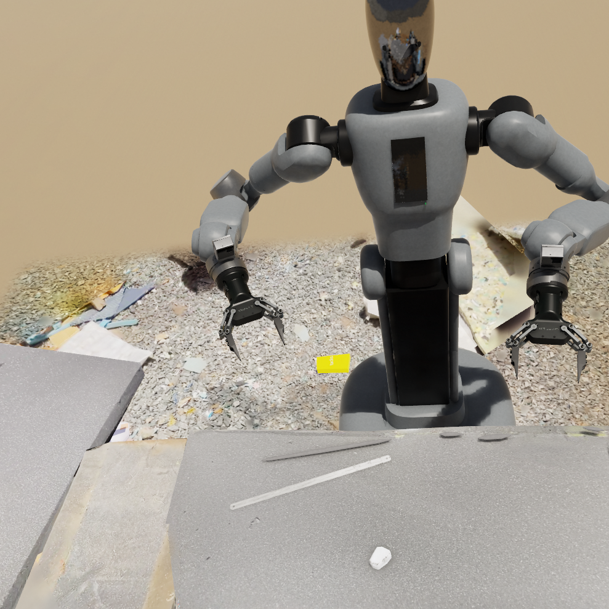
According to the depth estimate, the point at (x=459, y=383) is 7.3 feet from the camera.
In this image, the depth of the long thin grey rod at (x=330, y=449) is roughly 4.4 feet.
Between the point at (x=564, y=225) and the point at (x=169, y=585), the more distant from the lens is the point at (x=564, y=225).
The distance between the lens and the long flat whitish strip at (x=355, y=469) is 4.3 feet.
